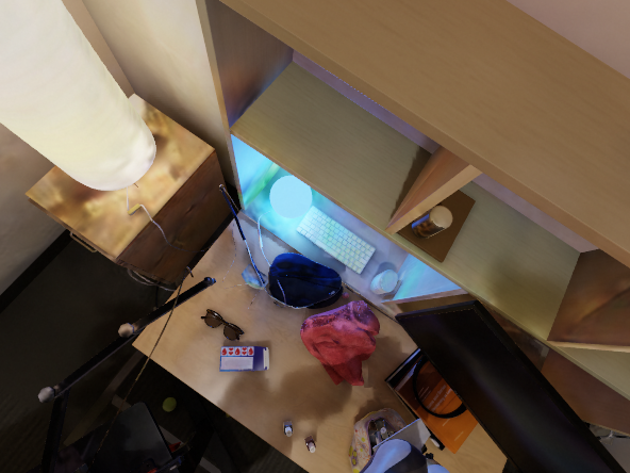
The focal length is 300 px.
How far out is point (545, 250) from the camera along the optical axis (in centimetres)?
64.5

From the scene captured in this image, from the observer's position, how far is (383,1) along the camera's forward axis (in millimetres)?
376

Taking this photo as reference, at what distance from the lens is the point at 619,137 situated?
1.224ft

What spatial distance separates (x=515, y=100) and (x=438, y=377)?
0.853 metres

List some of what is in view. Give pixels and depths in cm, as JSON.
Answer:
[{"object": "monitor", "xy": [519, 392], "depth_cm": 63.4}, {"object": "red towel", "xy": [346, 343], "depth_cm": 88.6}, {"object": "white keyboard", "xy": [314, 221], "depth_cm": 107.7}, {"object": "pale blue disc", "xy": [282, 195], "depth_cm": 95.3}, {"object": "dark blue pouch", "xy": [312, 276], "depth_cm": 98.6}]

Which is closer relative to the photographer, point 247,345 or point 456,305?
point 456,305

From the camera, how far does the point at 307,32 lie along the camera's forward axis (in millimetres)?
343

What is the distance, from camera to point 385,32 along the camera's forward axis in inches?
14.26

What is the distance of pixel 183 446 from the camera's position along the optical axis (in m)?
0.859

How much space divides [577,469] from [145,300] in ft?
5.898

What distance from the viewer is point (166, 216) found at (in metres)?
1.139

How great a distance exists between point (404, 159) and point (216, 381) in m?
0.836

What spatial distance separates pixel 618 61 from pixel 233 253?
37.65 inches

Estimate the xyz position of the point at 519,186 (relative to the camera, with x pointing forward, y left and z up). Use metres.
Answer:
(0.337, -0.224, 0.052)

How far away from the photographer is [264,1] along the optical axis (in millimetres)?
346

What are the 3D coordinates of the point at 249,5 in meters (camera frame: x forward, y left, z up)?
(0.342, 0.075, 0.257)

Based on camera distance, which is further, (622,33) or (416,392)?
(416,392)
